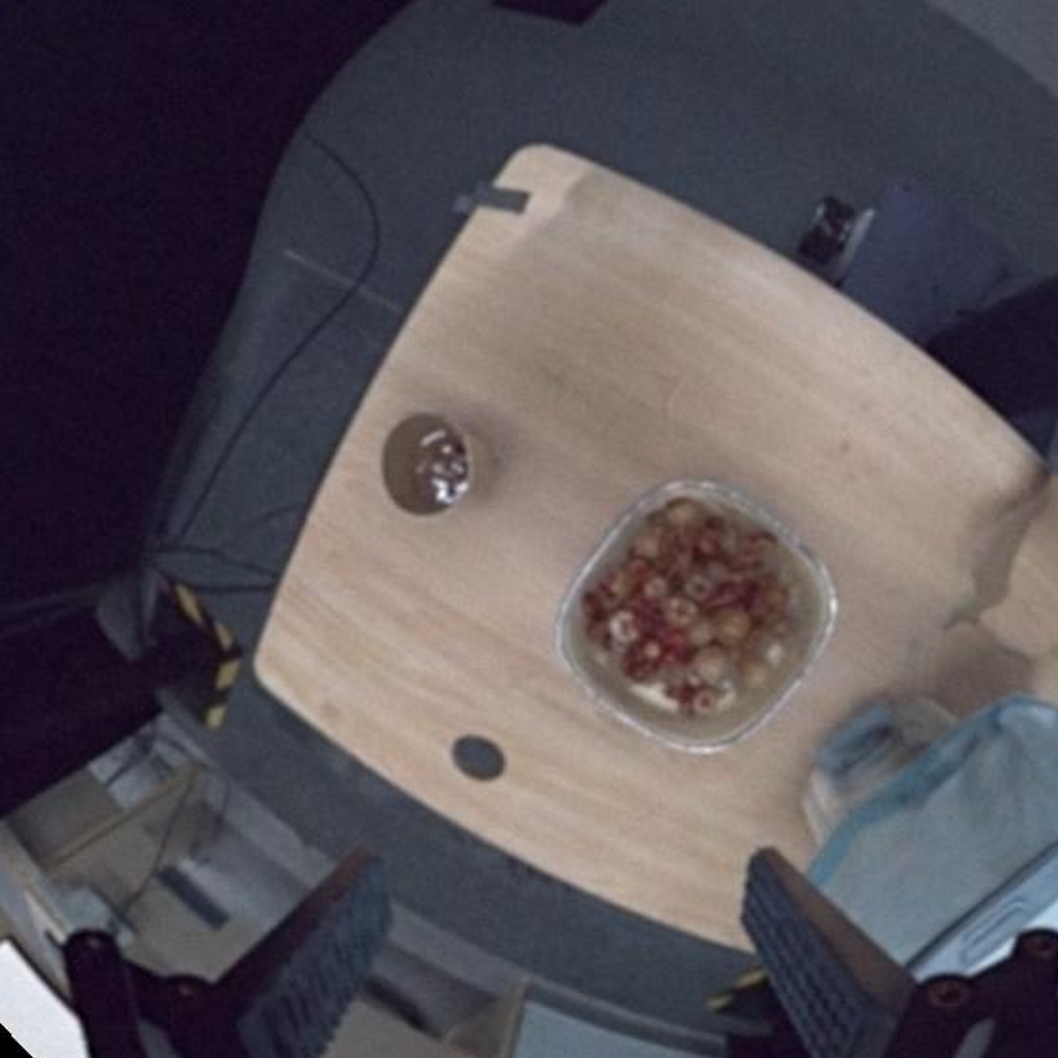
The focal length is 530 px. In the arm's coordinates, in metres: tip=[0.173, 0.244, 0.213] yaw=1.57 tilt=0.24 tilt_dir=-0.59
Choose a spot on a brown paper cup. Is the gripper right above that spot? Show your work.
Brown paper cup: pixel (441, 481)
Where the gripper would land: (608, 650)
Offset right in the image ≈ -0.132 m
Offset up in the image ≈ 0.099 m
Image right, in the arm's axes = (cos(yaw), sin(yaw)) = (cos(1.57), sin(1.57)) = (0.001, 1.000)
Image up, in the arm's axes = (-sin(yaw), cos(yaw)) = (-1.000, 0.001)
Move = offset right × image right + offset up × image up = -0.132 × (0.001, 1.000) + 0.099 × (-1.000, 0.001) = (-0.099, -0.132) m
New position = tip + move = (0.173, 0.244) + (-0.099, -0.132) = (0.074, 0.112) m
Length of the move = √((-0.099)² + (-0.132)²) = 0.165 m
Lined up (within 0.02 m)? 0.165 ≥ 0.02, so no
